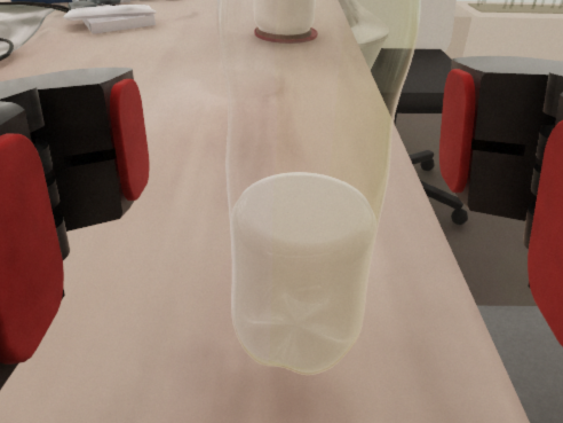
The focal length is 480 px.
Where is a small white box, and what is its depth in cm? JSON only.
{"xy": [109, 26], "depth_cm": 65.5}
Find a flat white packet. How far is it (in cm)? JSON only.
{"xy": [125, 12], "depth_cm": 67.3}
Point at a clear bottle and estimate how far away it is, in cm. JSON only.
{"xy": [303, 157], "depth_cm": 14.8}
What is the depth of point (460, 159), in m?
0.134
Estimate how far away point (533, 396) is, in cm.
59.6
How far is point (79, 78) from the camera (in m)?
0.137
